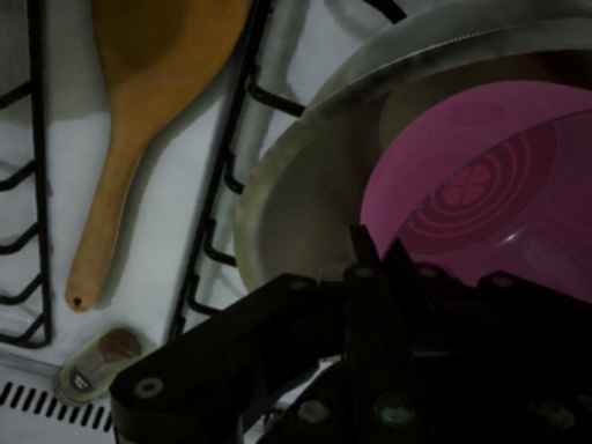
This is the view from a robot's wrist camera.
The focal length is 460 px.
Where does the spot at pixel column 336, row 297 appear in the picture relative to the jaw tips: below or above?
below

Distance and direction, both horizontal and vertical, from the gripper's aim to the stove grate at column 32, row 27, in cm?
left by 16 / up by 8

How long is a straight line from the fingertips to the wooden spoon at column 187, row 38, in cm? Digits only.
14

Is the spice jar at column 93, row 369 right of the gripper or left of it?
left

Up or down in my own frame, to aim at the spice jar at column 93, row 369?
down

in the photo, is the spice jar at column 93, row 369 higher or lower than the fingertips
lower

